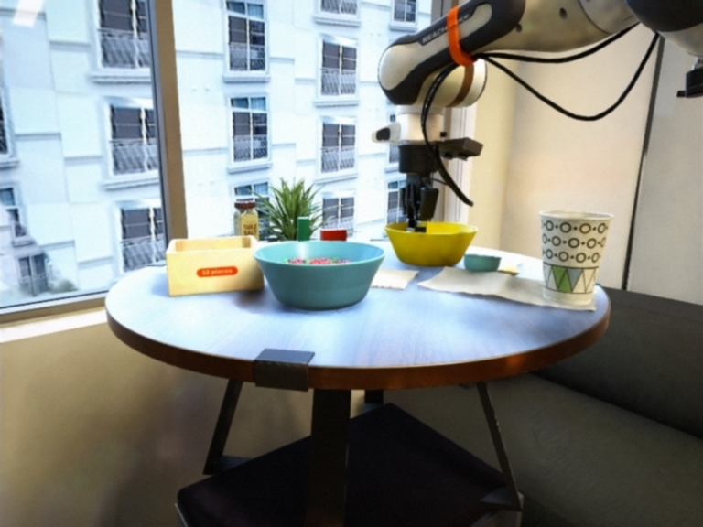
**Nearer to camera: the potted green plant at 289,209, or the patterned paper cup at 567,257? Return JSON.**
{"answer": "patterned paper cup"}

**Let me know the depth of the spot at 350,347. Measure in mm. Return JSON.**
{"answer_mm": 443}

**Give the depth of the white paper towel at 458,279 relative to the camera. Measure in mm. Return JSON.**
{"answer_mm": 699}

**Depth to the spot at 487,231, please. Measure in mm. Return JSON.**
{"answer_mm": 2161}

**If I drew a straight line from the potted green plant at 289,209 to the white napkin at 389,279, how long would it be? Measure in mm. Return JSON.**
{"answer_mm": 813}

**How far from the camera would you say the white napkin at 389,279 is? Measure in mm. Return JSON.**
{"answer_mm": 704}

